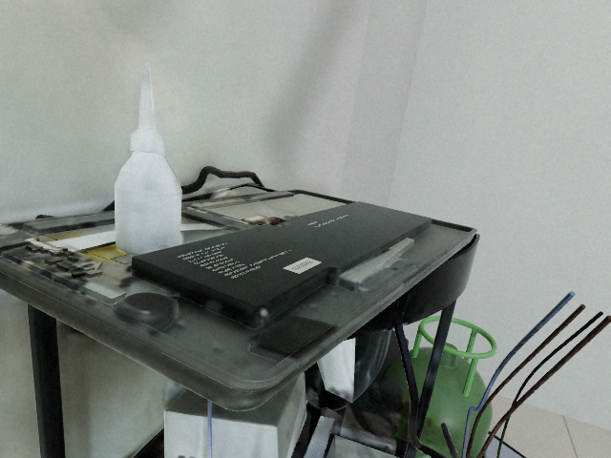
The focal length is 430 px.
Input: Tell me the distance between the camera and the open grey laptop at (x=295, y=304). Answer in a sentence.
Output: From the viewpoint of this photo, the open grey laptop at (x=295, y=304) is 193mm away.
Input: How far does the white glue bottle at (x=159, y=211) lie from the point of view of this shot? Answer in a sentence.
Output: The white glue bottle at (x=159, y=211) sits 216mm from the camera.
Input: Camera distance of pixel (x=288, y=392)? Answer in a sentence.
Output: The z-distance from the camera to pixel (x=288, y=392) is 495mm.
